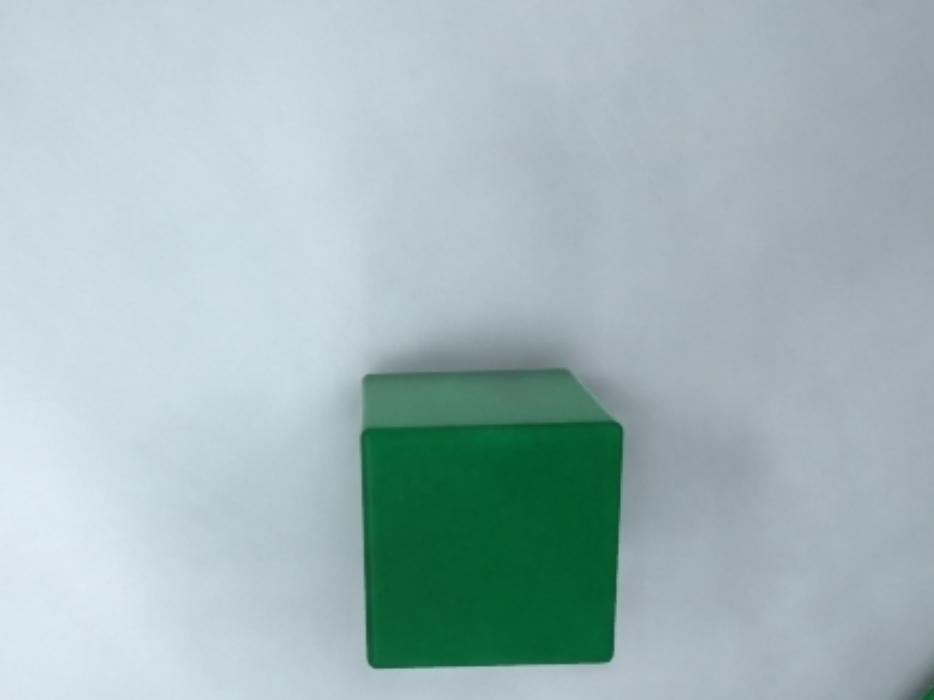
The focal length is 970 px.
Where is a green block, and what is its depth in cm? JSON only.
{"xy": [468, 459], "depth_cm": 18.1}
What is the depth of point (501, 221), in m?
0.219
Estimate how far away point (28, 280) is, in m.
0.222
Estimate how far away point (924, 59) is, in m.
0.211
